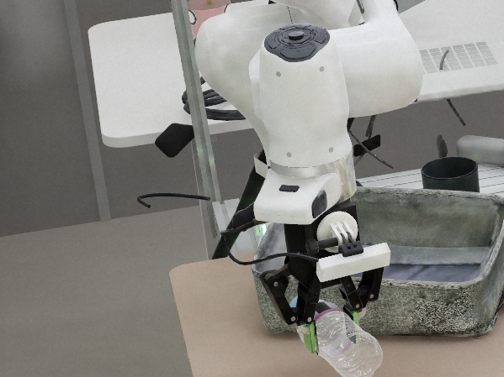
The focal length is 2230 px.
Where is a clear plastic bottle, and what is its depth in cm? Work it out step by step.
Position in the image: (338, 344)
Endpoints: (326, 360), (356, 325)
Apparent size = sqrt((356 - 326)^2 + (360 - 325)^2) = 46 px
Physical size: about 5.1 cm
Depth = focal length * physical size / apparent size = 2230 * 5.1 / 46 = 247.2 cm
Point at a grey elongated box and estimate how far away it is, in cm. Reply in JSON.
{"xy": [477, 151], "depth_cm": 340.1}
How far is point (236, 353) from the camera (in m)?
2.622
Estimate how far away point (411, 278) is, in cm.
274.5
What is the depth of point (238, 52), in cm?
289.0
